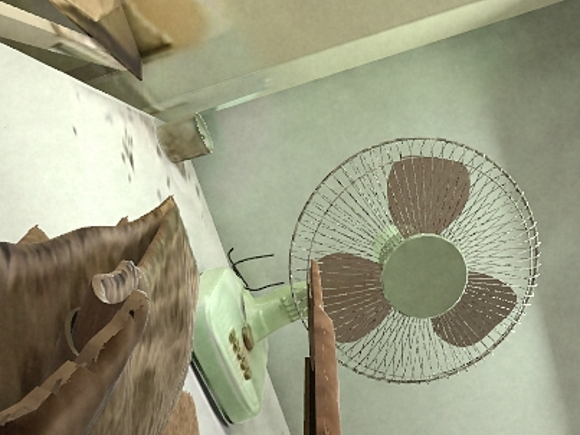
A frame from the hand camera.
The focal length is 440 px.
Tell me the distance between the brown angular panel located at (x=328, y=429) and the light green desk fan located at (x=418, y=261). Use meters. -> ~0.589 m
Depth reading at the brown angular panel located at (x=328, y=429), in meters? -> ~0.100 m
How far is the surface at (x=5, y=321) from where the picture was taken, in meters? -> ~0.158 m
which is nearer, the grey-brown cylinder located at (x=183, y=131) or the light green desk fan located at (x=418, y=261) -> the light green desk fan
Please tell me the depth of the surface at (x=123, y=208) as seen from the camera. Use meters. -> ~0.649 m
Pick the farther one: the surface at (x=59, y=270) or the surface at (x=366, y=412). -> the surface at (x=366, y=412)
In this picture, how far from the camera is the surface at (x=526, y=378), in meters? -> ~1.045 m
